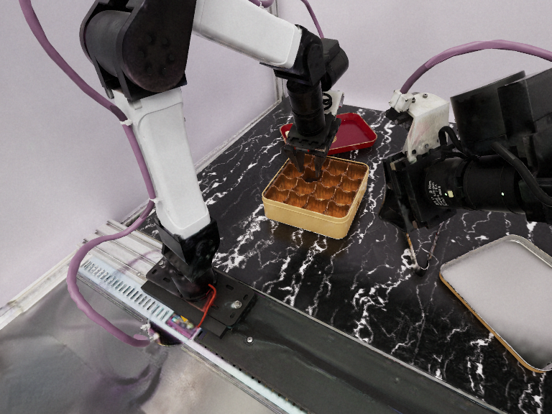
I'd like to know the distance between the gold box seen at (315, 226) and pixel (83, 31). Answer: 458mm
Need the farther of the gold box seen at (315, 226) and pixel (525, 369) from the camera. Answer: the gold box seen at (315, 226)
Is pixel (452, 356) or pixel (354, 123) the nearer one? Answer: pixel (452, 356)
